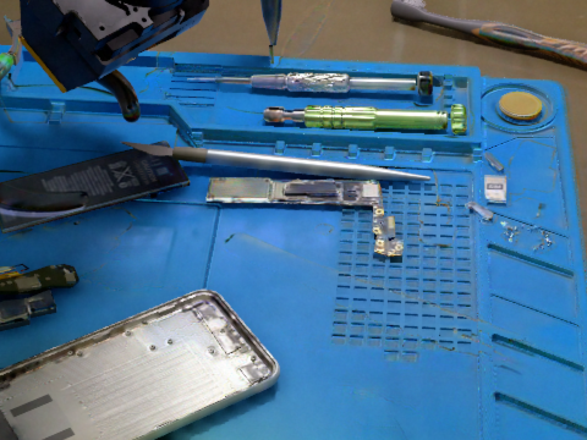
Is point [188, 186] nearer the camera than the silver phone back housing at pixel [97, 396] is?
no
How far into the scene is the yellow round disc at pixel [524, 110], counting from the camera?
719 millimetres
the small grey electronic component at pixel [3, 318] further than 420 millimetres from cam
yes
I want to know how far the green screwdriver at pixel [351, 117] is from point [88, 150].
138 millimetres
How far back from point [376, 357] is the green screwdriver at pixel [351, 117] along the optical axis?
117 millimetres
